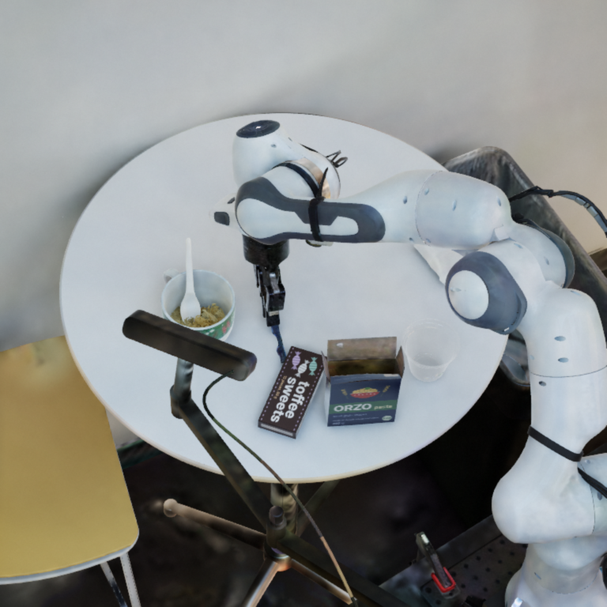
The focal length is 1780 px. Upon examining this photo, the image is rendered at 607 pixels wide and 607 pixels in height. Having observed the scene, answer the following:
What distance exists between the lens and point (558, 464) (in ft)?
8.028

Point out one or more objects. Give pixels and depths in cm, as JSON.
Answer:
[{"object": "white spoon", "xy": [190, 300], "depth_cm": 291.5}, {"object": "open dark blue box", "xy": [378, 376], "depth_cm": 272.5}, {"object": "small clear cup", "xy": [426, 356], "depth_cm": 291.6}, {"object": "candy package", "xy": [295, 405], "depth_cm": 283.0}]

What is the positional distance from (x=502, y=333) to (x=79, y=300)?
2.712 ft

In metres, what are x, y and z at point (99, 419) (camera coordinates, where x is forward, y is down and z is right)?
(3.154, 0.205, -0.361)

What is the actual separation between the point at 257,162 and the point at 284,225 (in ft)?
0.484

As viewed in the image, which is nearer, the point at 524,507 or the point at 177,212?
the point at 524,507

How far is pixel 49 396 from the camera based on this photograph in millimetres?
3185

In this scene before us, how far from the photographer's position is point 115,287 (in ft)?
9.770

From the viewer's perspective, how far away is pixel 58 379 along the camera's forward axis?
126.01 inches

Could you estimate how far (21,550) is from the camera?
3.010 meters

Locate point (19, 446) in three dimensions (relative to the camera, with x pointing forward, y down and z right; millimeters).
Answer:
(3135, 252, -501)

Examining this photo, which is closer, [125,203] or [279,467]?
[279,467]

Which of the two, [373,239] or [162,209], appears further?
[162,209]

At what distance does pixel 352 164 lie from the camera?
3148 mm

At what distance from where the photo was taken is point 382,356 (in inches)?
108.43

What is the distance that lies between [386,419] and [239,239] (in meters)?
0.436

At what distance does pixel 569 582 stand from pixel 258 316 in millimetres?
696

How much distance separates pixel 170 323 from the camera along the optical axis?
2.310m
